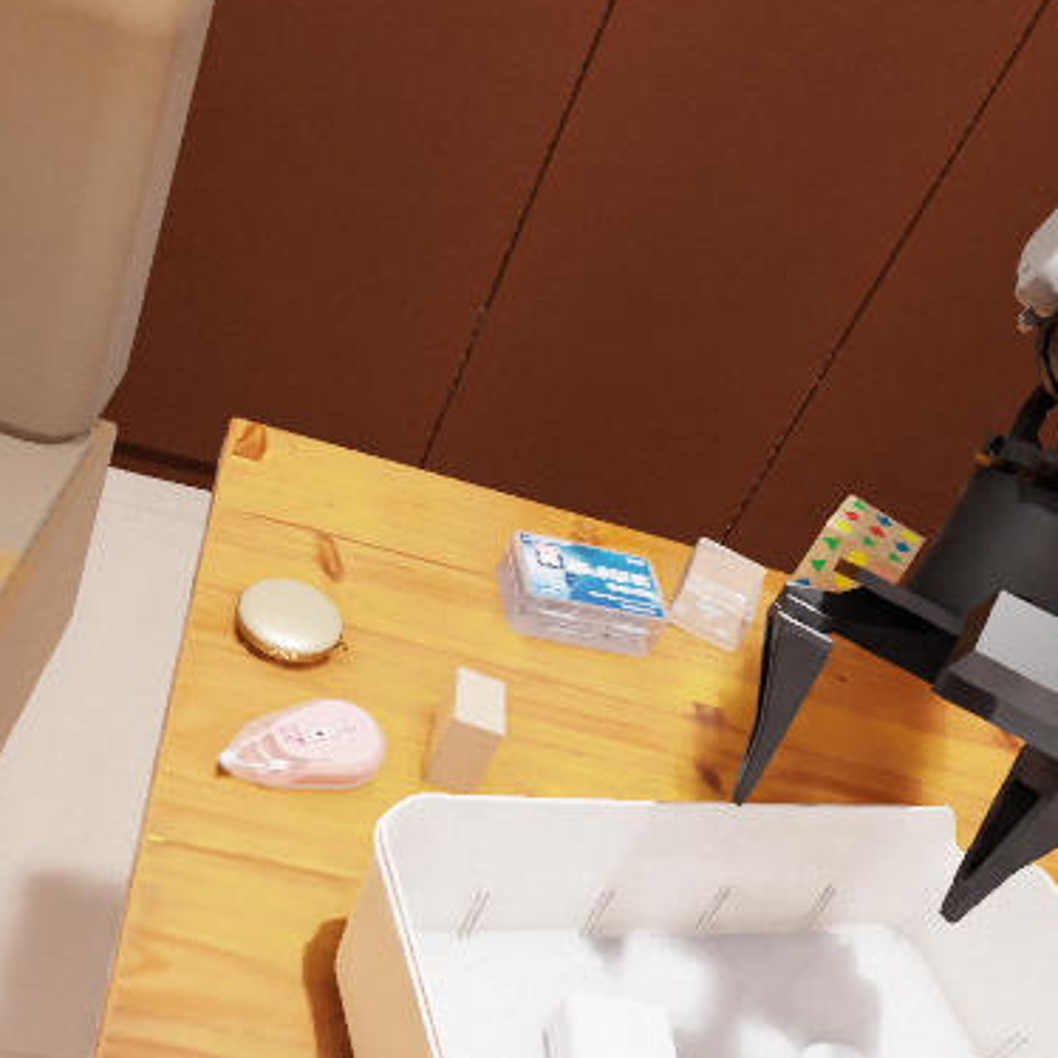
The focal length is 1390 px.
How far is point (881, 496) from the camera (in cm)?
192.5
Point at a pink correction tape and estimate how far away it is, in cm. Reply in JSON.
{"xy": [298, 759], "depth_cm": 63.1}
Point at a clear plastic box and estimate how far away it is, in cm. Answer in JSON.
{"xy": [705, 595], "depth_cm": 82.0}
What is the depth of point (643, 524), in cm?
194.7
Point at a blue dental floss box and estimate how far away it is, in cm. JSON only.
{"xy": [595, 584], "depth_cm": 78.6}
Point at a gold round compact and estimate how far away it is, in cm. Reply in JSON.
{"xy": [275, 606], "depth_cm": 70.6}
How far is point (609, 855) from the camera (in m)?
0.59
